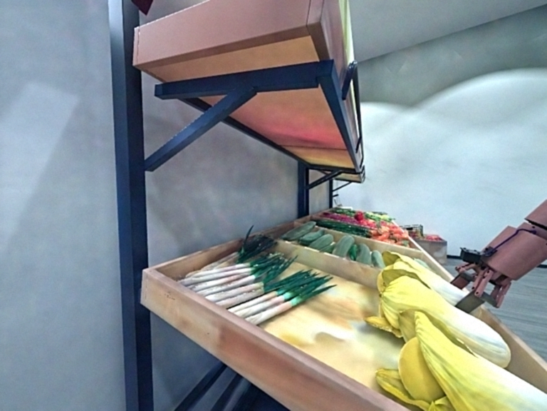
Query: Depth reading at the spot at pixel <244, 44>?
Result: 24.0 cm
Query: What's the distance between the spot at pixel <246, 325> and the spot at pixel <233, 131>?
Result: 67.0 cm
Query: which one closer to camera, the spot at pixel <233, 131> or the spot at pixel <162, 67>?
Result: the spot at pixel <162, 67>
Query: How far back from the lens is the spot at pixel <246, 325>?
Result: 25.1 cm
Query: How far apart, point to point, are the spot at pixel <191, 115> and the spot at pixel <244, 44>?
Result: 38.4 cm
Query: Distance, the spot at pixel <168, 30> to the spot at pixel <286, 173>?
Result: 96.0 cm
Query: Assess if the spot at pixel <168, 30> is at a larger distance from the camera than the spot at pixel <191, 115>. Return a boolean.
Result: false
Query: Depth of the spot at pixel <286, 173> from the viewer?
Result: 121.8 cm
